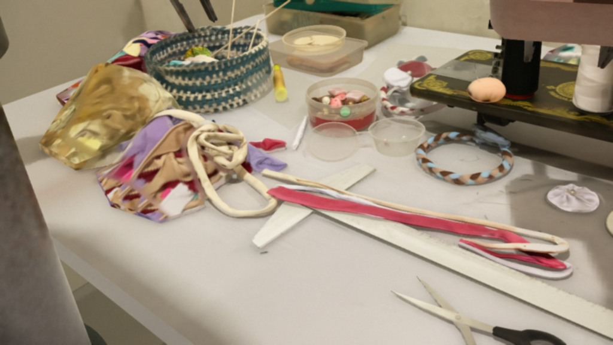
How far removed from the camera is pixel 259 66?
0.94m

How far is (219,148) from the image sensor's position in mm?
711

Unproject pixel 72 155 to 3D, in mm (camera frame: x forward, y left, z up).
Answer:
(796, 321, 23)

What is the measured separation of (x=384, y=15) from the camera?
3.728 ft

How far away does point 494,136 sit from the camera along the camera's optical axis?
72.6cm

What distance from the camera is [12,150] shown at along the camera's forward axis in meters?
0.31

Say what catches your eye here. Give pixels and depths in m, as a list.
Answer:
- black handled scissors (521, 336): 0.460 m

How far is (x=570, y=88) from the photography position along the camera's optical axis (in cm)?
72.0

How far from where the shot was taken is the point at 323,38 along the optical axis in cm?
108.5

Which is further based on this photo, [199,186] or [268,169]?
[268,169]

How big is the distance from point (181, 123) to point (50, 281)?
0.43 meters

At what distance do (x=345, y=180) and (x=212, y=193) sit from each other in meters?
0.16

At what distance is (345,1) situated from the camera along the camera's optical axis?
3.615ft

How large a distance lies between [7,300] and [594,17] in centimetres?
43.1

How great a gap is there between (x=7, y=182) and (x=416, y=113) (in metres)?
0.60

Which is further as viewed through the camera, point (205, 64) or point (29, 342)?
point (205, 64)

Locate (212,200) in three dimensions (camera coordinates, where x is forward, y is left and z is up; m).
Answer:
(0.676, 0.110, -0.033)

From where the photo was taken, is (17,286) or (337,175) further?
(337,175)
